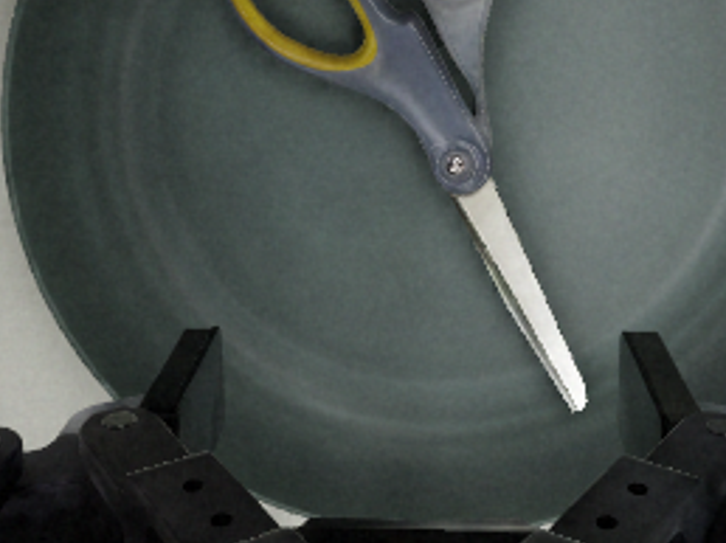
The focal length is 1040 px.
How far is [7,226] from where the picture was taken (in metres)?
0.333

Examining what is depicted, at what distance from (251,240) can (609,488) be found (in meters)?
0.208

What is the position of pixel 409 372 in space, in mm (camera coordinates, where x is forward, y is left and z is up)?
(351, -16, -32)

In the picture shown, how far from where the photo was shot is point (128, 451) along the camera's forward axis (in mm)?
156

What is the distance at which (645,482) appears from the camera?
137 millimetres

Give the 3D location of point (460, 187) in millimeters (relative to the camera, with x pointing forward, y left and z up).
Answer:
(309, -29, 26)

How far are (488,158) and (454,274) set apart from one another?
0.149ft

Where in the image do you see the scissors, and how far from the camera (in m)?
(403, 71), 0.294 m

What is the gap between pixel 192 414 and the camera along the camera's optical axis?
0.604 feet

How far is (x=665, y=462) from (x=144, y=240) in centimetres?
21.2

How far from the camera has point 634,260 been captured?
0.333m

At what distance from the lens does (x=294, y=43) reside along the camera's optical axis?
0.294 m

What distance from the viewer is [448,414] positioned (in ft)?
1.164

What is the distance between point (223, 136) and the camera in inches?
12.41
